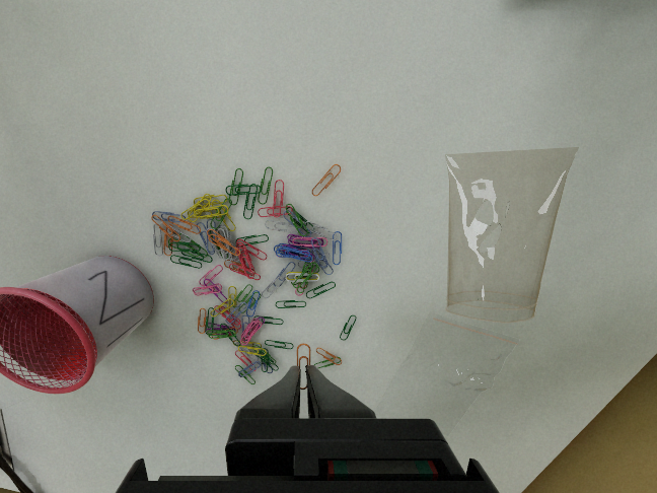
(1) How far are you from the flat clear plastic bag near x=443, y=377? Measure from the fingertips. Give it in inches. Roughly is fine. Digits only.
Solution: 8
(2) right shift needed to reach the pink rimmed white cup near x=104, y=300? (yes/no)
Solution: No
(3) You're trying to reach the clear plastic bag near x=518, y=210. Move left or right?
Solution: right
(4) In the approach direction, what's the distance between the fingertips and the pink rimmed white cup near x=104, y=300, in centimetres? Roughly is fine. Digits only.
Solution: 8
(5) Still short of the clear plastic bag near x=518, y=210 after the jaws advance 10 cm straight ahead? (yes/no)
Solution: No
